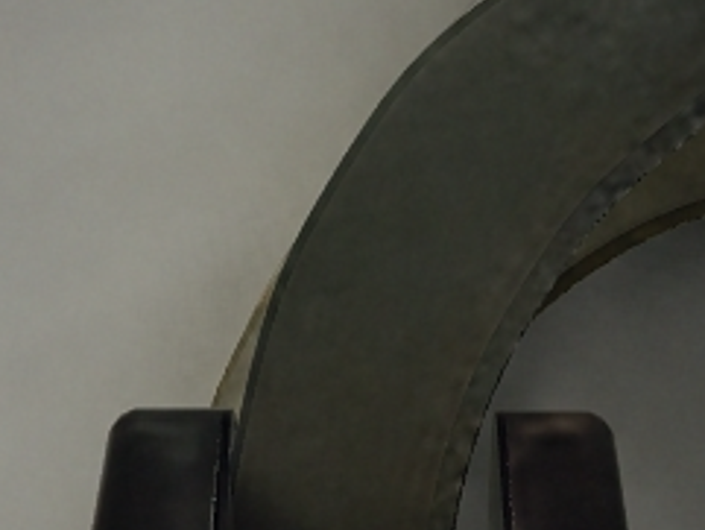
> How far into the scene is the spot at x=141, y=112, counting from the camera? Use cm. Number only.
19.3
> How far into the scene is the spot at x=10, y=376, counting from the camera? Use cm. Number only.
19.6
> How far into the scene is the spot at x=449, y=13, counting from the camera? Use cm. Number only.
19.2
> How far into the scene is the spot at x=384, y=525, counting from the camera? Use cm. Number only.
11.1
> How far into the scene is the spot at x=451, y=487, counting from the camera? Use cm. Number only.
11.0
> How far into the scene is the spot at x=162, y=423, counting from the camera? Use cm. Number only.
11.4
